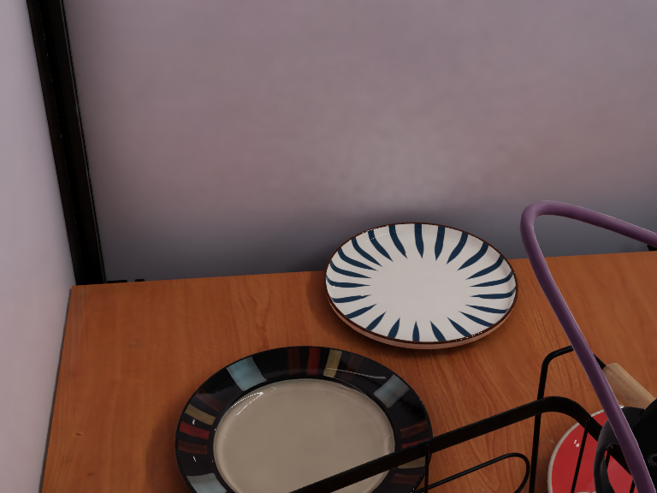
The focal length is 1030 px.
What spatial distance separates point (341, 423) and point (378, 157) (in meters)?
0.322

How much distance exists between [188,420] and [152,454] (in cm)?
4.4

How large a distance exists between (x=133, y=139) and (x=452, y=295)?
14.62 inches

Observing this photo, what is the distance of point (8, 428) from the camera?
0.790m

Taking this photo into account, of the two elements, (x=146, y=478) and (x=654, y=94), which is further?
(x=654, y=94)

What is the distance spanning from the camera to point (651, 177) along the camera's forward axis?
118.7 centimetres

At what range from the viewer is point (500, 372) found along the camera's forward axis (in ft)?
3.281

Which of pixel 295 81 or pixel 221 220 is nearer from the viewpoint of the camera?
pixel 295 81

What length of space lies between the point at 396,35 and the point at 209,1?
0.625ft

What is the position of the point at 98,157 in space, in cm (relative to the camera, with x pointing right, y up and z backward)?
(-24.1, 9.4, -108.4)

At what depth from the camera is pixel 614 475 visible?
88.4 cm

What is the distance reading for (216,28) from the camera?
1.015 m

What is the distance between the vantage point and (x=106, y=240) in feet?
3.763

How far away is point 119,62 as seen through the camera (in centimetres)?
102.4

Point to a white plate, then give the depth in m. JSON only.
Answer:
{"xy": [389, 290], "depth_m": 1.088}

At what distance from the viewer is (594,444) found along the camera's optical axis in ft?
2.962

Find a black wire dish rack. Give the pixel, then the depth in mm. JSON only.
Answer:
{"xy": [563, 405], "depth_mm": 758}

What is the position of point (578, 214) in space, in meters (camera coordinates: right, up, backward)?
(0.121, 0.015, -0.500)

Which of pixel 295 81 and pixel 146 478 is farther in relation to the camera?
pixel 295 81
